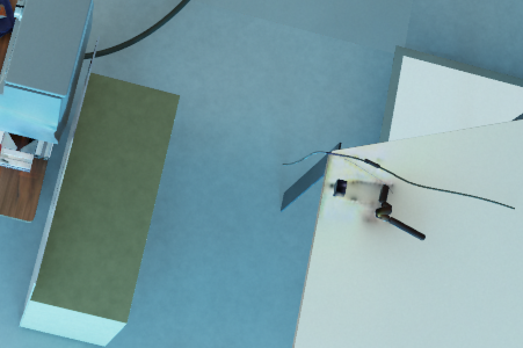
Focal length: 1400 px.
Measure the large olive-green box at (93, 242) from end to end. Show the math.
Actual size ≈ 76.1 cm
Edges: (69, 337), (135, 83)
Size in pixels = sqrt((135 - 69)^2 + (337 - 83)^2) = 262 px
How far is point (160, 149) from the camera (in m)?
3.75
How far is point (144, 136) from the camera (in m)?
3.75
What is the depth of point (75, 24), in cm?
314.6
